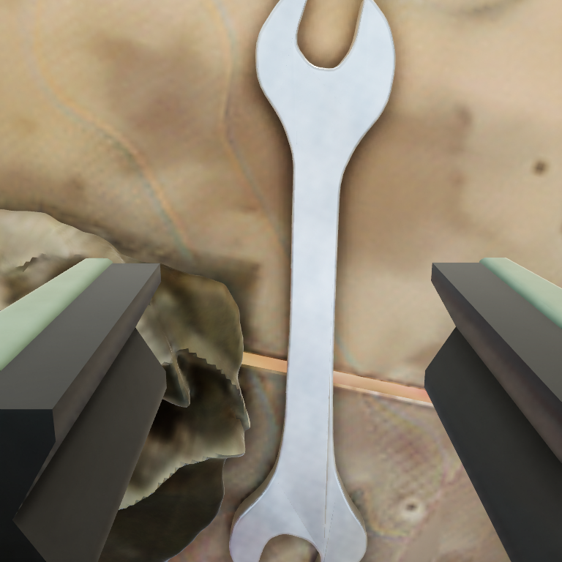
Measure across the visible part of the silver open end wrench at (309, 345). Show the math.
Physical size ≈ 12.0 cm
Edges: (299, 537), (325, 68)
Size in the image = √((325 − 299)² + (537 − 68)²) = 470 px
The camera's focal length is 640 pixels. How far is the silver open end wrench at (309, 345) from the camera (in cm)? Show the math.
Distance = focal length × physical size ÷ size in the image = 640 × 12.0 ÷ 470 = 16.3 cm
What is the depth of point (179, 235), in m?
0.158
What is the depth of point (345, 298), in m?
0.162
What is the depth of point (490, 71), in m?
0.147
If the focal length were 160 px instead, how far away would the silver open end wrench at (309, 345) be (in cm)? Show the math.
Distance = focal length × physical size ÷ size in the image = 160 × 12.0 ÷ 470 = 4.1 cm
